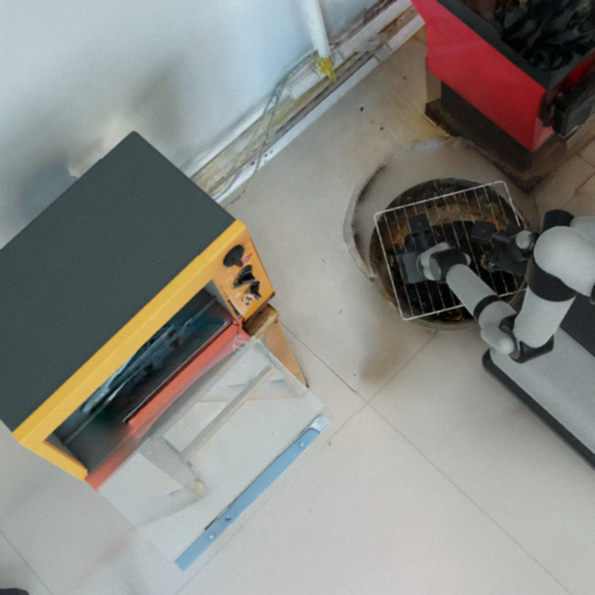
<question>Need depth of the toaster oven seen at 132,238 from the camera.
A) 2.58 m B) 1.69 m C) 6.04 m D) 3.95 m</question>
<answer>B</answer>
<question>What's the z-distance of the spot at 552,200 from the camera?
A) 5.13 m B) 2.44 m C) 1.16 m</question>
<answer>B</answer>
<question>What's the camera depth reading for the spot at 346,102?
A) 2.62 m B) 1.22 m</question>
<answer>A</answer>
<question>Camera distance of the spot at 479,11?
A) 1.28 m B) 1.97 m</question>
<answer>B</answer>
